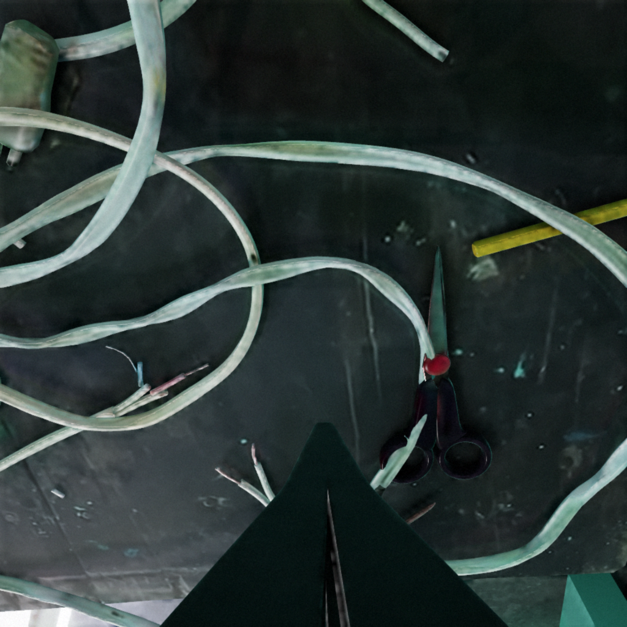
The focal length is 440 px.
Camera-to-black handled scissors near x=443, y=400 range? Round it. Answer: approx. 21 centimetres
Camera-to-yellow rod near x=501, y=243 range? Round it. Answer: approx. 18 centimetres
Camera-to-long white cable near x=273, y=269 range? Round it. Answer: approx. 18 centimetres
Camera-to-point at x=187, y=387 range? Round it. Answer: approx. 22 centimetres
